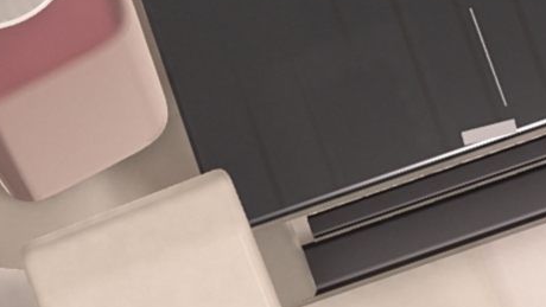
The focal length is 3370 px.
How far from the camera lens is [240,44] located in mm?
749

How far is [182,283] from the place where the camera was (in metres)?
0.52

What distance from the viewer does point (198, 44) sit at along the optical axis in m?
0.75

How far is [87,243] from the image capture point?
1.728 ft

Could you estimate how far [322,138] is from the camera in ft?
2.44

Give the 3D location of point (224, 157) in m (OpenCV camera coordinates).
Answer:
(-0.011, 0.001, 0.745)

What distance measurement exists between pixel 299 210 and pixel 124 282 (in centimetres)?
22.2

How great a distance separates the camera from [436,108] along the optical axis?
74.5cm

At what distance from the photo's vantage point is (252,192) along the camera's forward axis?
2.439 feet

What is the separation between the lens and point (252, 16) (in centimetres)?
75.0

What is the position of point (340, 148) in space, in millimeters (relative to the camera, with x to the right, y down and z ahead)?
(15, -1, 744)

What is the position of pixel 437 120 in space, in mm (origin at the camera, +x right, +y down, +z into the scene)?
(36, -7, 745)

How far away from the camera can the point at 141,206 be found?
530 mm
